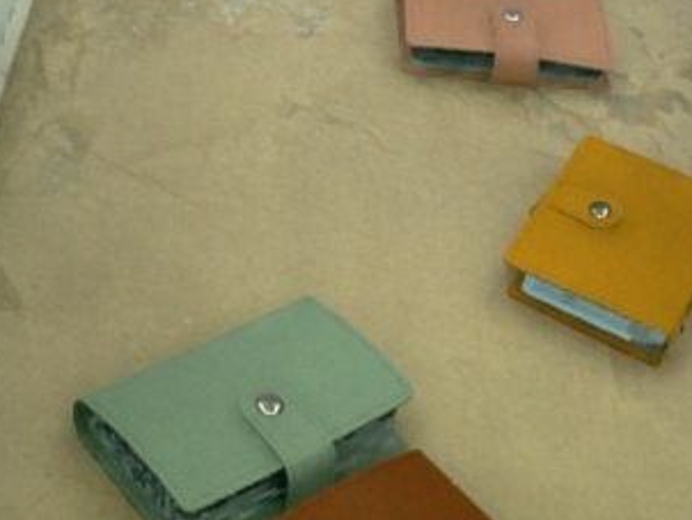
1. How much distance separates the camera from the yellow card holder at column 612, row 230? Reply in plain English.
Roughly 74.9 cm from the viewpoint.
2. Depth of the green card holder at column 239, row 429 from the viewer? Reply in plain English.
The green card holder at column 239, row 429 sits about 63.3 cm away.
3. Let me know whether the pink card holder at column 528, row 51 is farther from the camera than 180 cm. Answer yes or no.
no
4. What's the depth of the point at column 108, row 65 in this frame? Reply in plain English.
Looks like 82.3 cm.
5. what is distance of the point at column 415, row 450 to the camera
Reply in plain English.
65.3 cm from the camera.
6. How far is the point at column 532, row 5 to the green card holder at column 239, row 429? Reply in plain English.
Around 33.2 cm.
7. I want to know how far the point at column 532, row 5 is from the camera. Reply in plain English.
87.0 cm.
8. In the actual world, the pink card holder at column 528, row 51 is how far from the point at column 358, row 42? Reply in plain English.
Roughly 8.7 cm in a straight line.
